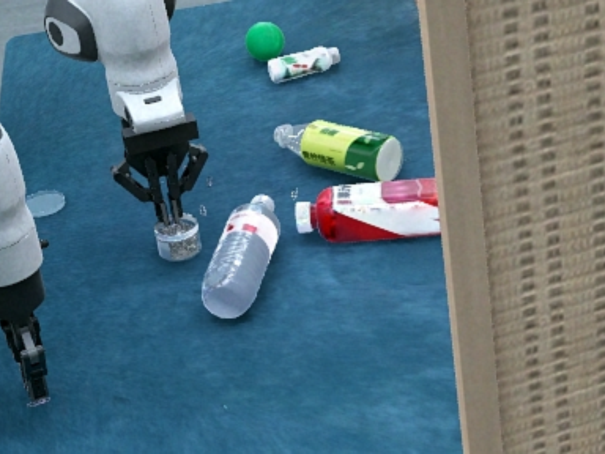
- the depth at the surface at column 172, row 158? Use a full sentence.
- Relative to the camera, the surface at column 172, row 158 sits at a depth of 2.02 meters.
- From where this photo was taken, how far away is the clear round lid seen at column 46, row 200? Use a full sentence.
- The distance between the lens and the clear round lid seen at column 46, row 200 is 2.26 meters.
- Range to the red juice bottle seen at column 341, row 213? Use a full sentence.
- Looking through the camera, the red juice bottle seen at column 341, row 213 is about 2.03 meters away.
